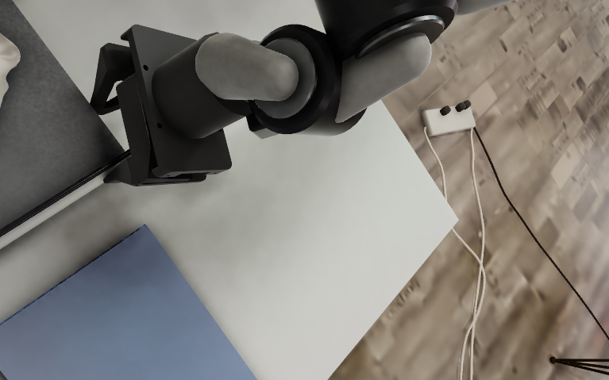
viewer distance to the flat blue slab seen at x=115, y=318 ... 379 millimetres
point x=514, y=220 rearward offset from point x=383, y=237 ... 1357 millimetres
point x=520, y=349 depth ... 1783 millimetres
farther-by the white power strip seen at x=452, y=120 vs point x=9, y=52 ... 1484 millimetres
